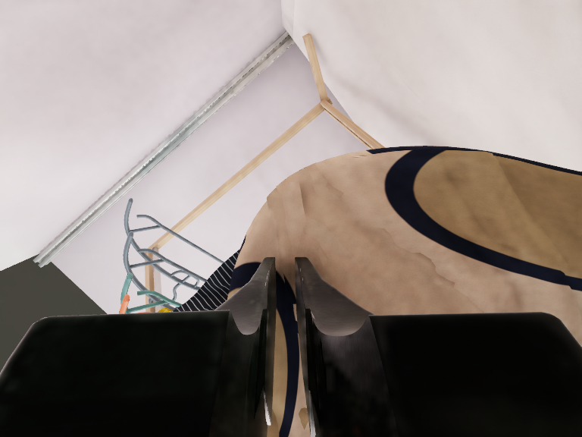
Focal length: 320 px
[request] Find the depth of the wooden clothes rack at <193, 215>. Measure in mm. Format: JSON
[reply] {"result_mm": 738}
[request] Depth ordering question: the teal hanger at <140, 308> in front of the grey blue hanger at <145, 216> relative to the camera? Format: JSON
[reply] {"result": true}
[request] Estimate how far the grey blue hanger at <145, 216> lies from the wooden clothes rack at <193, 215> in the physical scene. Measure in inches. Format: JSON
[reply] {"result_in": 9}
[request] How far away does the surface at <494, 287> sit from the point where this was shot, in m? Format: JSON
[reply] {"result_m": 0.14}
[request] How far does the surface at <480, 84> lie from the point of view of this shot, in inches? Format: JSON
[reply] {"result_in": 11}
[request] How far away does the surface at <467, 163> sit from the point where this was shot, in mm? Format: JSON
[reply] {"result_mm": 135}
